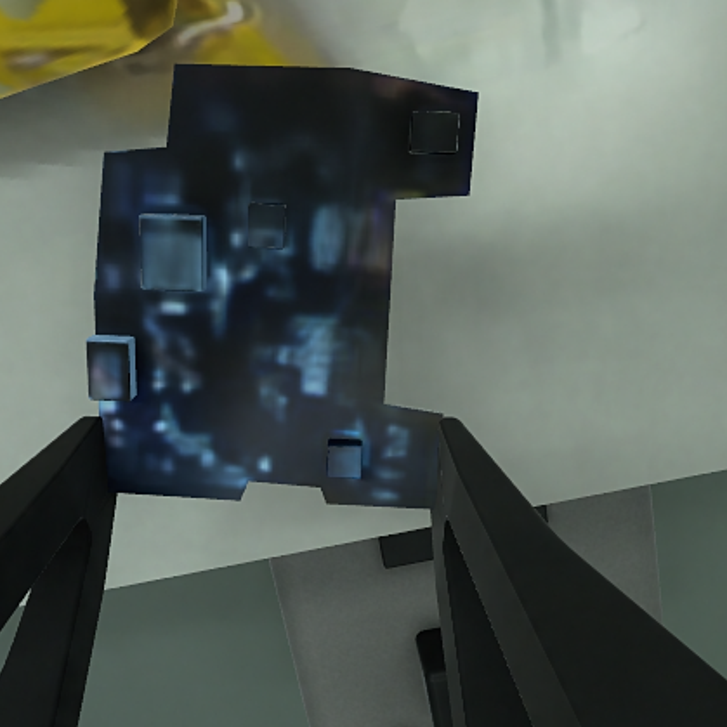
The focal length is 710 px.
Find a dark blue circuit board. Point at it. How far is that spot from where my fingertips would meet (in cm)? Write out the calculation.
Where the fingertips would meet: pixel (272, 444), depth ≈ 11.0 cm
Dark blue circuit board: pixel (283, 325), depth ≈ 10.0 cm
Forward = object depth − fingertip depth = 10.0 − 11.0 = -1.0 cm
Right of the fingertips ≈ 0.2 cm
Down from the fingertips ≈ -1.8 cm
Total distance = √(forward² + right² + down²) = √((-1.0)² + 0.2² + (-1.8)²) = 2.1 cm
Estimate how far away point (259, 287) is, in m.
0.099
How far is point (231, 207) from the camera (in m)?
0.097
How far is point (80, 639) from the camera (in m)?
0.097
